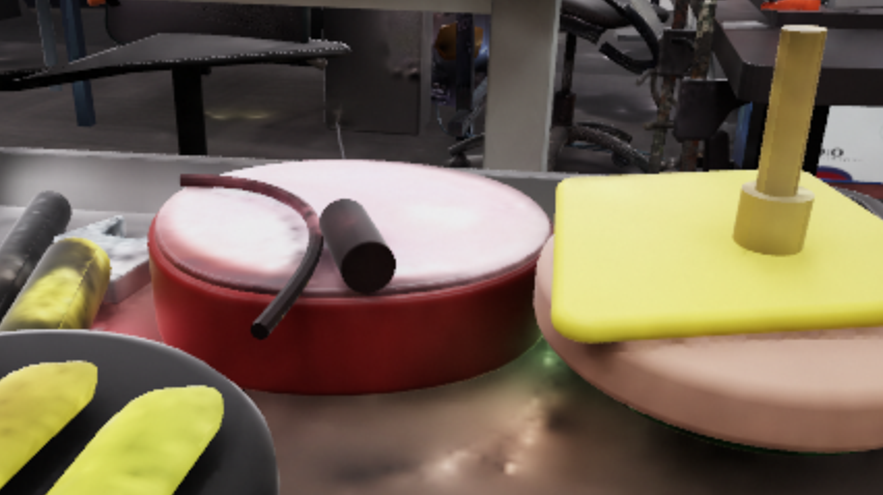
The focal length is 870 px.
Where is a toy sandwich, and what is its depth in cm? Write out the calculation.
Pixel: (784, 201)
Endpoints: (765, 254), (811, 24)
Size in the image = sqrt((811 - 765)^2 + (254 - 24)^2) = 235 px
True size: about 4.5 cm
Distance = focal length * true size / size in the image = 870 * 4.5 / 235 = 16.7 cm
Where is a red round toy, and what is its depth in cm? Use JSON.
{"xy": [276, 309], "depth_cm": 18.1}
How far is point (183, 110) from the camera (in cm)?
158.4
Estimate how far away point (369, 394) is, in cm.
20.9
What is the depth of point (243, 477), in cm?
12.2
